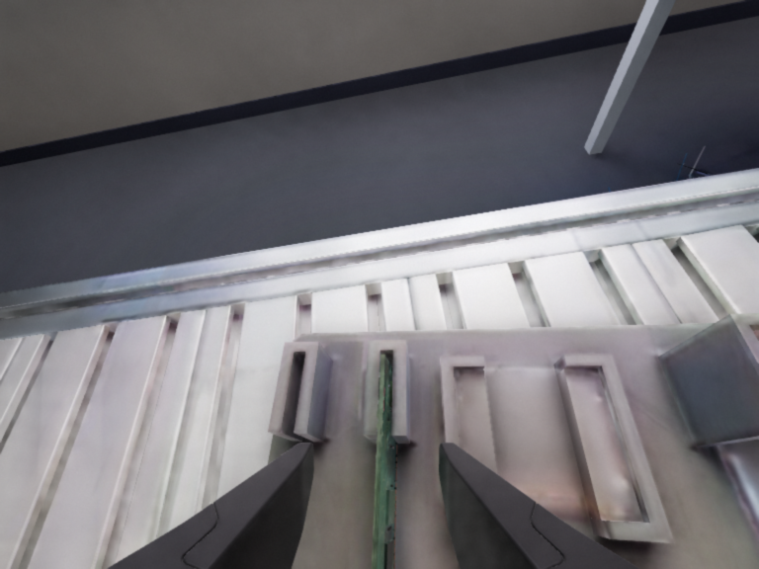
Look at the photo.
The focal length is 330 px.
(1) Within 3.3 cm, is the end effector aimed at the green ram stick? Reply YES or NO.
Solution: YES.
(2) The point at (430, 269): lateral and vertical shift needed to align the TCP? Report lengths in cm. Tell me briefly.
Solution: Jog 2.9 cm right and 5.4 cm up.
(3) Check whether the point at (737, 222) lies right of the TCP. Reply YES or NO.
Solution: YES.
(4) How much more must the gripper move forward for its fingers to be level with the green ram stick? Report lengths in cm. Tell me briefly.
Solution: Roughly 1.4 cm ahead of the tips.
